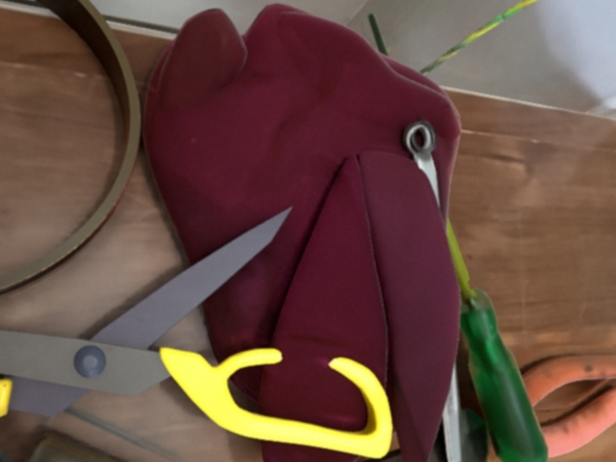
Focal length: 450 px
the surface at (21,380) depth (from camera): 17cm
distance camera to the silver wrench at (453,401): 27cm
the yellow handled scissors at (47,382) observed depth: 17cm
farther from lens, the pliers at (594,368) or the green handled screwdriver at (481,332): The pliers
